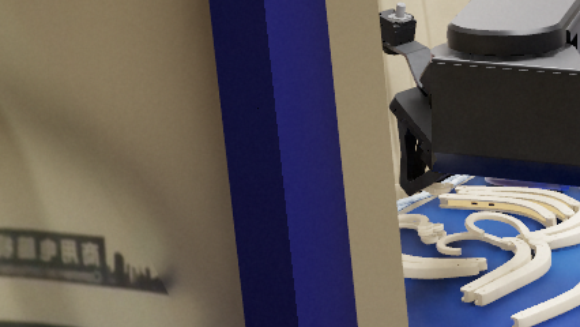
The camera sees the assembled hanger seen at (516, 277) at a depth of 2.31 m.
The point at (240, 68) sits 1.67 m from the camera.
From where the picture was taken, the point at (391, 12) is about 2.41 m away.
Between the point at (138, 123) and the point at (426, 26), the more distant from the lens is the point at (426, 26).
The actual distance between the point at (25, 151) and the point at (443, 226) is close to 0.59 m.
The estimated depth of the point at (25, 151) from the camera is 1.93 m.
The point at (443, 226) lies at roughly 2.43 m from the camera.
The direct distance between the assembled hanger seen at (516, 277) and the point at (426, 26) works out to 0.34 m.
